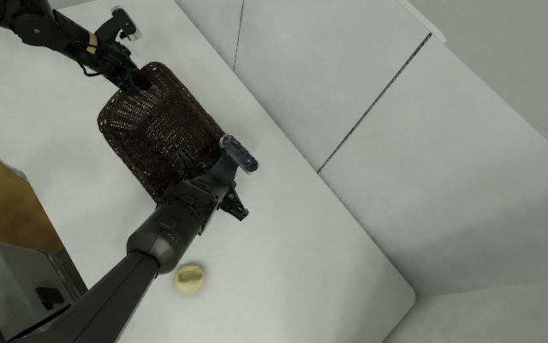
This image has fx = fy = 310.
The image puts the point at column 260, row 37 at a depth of 0.740 m.
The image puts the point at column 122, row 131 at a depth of 0.676 m.
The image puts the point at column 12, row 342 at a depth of 0.200 m.
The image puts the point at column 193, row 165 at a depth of 0.536 m.
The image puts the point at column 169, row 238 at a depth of 0.311 m.
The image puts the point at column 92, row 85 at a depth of 0.784 m.
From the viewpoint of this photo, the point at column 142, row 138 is 0.714 m away.
